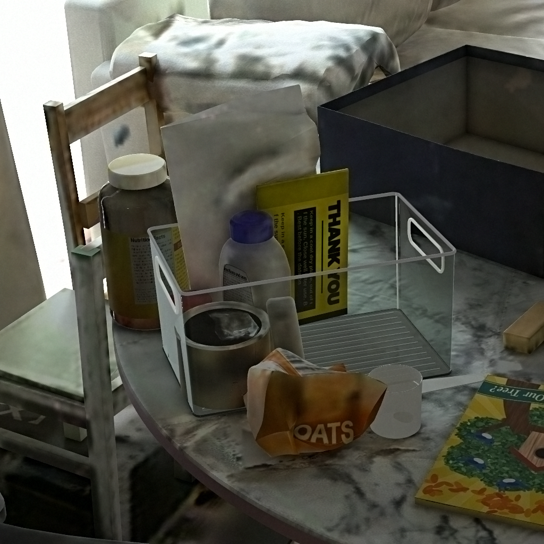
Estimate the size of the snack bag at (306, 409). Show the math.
True size ≈ 11.1 cm
Edges: (243, 394), (369, 425)
Apparent size = √((369 − 243)² + (425 − 394)²) = 130 px
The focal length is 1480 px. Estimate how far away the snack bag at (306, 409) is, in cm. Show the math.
Depth = focal length × true size / apparent size = 1480 × 11.1 / 130 = 126.4 cm
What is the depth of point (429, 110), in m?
1.78
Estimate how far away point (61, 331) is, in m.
2.41
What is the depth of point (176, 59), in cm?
259.6
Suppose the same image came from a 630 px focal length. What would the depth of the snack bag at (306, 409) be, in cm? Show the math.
Depth = focal length × true size / apparent size = 630 × 11.1 / 130 = 53.8 cm
